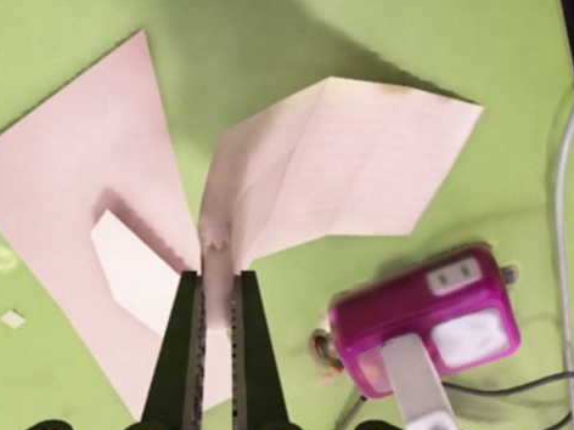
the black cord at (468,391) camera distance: 38.0 cm
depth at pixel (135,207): 31.8 cm
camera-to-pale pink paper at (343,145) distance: 28.3 cm
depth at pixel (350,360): 35.5 cm
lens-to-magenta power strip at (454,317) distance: 34.2 cm
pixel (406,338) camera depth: 34.2 cm
